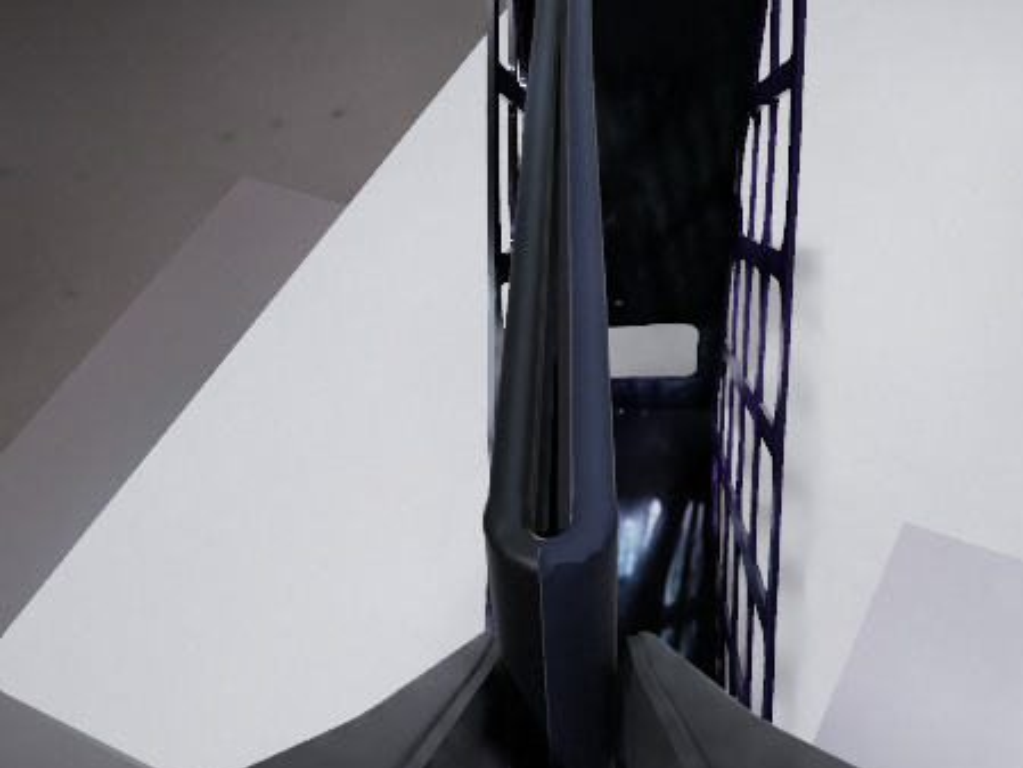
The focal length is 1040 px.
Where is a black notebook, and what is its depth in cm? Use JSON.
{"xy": [543, 381], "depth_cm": 10.5}
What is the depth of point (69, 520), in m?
1.36
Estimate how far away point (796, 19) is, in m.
0.24
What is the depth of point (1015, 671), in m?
0.41
